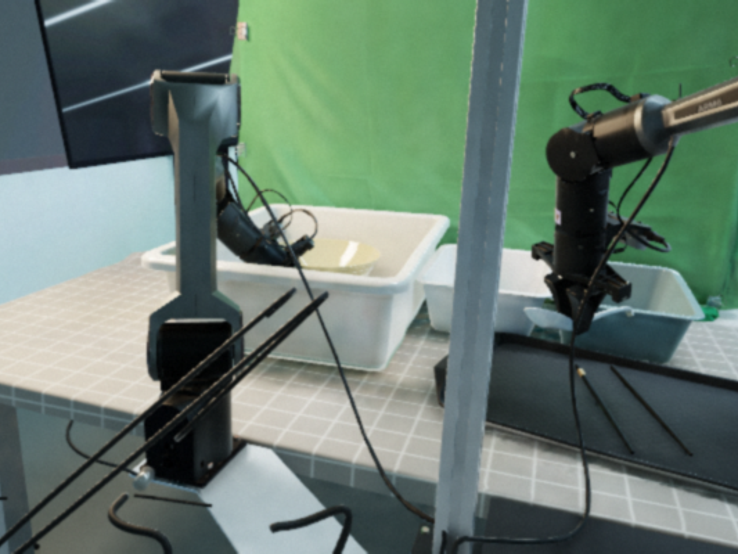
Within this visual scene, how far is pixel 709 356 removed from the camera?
1024 millimetres

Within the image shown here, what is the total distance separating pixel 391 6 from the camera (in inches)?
48.99

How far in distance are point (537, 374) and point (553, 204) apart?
18.31 inches

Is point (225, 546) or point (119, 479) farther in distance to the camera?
point (119, 479)

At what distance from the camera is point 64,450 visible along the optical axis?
6.553 feet

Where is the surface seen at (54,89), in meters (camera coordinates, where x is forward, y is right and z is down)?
(1.638, -0.828, -0.494)

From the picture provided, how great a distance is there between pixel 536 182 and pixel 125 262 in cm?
90.9

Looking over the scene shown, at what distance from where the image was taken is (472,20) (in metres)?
1.21

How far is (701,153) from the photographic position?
3.811ft

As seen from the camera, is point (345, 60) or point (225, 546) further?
point (225, 546)

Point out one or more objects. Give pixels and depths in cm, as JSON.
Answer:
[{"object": "spoon", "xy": [542, 322], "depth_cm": 76.9}]

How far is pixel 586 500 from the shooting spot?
2.027ft

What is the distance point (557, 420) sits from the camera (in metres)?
0.79

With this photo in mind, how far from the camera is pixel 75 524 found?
1.67m

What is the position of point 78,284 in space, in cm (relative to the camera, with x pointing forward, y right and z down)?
(124.3, -58.1, 1.5)

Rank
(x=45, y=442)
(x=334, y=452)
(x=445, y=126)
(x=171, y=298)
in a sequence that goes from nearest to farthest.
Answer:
(x=171, y=298), (x=334, y=452), (x=445, y=126), (x=45, y=442)

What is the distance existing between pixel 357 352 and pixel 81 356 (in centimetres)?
40.9

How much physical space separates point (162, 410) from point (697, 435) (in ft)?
2.06
